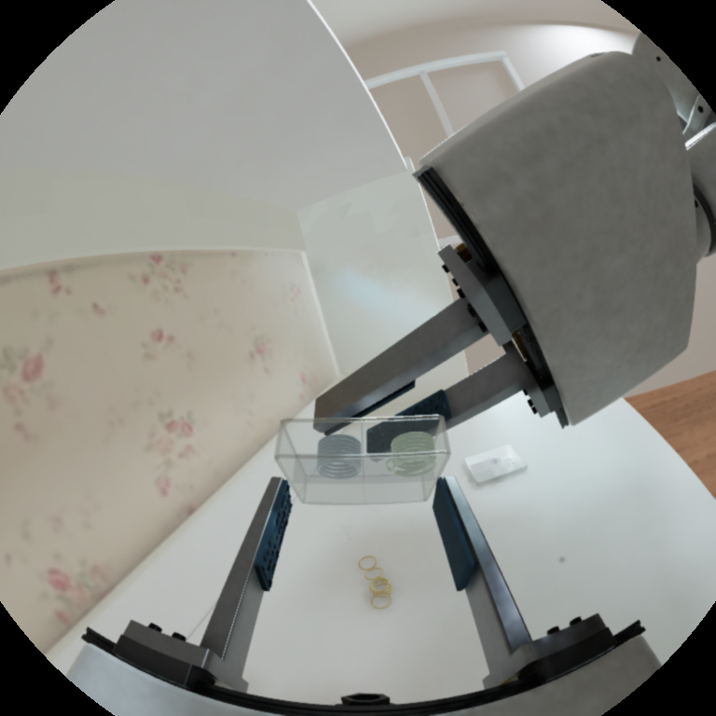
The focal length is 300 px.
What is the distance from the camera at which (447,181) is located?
2.50 inches

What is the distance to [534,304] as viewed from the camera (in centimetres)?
8.0

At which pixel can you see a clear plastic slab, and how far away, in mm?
(484, 467), 361 mm

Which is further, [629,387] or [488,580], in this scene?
[629,387]

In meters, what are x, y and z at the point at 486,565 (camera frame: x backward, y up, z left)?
(-0.077, -0.070, -0.043)

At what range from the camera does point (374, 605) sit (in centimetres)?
21.1

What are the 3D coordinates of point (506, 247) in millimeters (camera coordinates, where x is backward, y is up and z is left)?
(-68, 29, -39)

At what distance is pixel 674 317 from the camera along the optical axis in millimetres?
79

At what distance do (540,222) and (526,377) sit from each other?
0.255 feet

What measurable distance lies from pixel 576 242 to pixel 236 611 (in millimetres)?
146

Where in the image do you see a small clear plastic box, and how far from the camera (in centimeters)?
[404, 475], 12.4 centimeters

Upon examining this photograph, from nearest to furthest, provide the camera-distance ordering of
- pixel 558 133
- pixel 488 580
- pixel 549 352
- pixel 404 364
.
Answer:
pixel 558 133
pixel 488 580
pixel 549 352
pixel 404 364

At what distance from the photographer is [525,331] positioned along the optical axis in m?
0.099

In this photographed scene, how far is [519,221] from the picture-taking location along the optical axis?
6.3 centimetres

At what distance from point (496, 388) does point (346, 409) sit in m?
0.070

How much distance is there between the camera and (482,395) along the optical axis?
0.434 feet

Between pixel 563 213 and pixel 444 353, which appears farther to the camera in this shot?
pixel 444 353

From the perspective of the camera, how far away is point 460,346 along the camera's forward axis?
4.22 inches

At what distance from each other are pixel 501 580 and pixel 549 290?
94 mm
